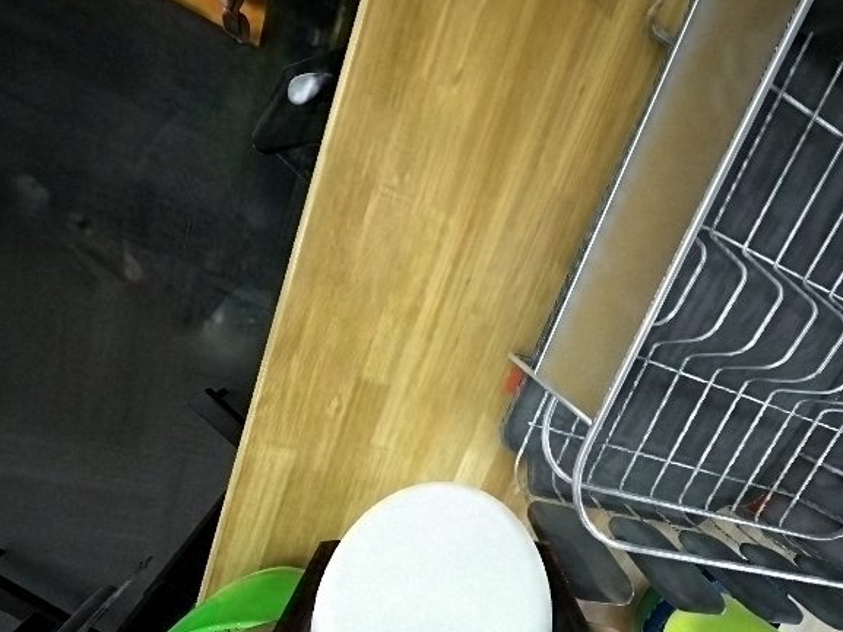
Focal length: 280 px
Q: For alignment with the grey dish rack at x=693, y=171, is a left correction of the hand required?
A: No
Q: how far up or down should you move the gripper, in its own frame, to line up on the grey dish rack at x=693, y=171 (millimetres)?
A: Shift 147 millimetres up.
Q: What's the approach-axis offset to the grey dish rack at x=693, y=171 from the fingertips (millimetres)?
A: About 17 millimetres, forward only.
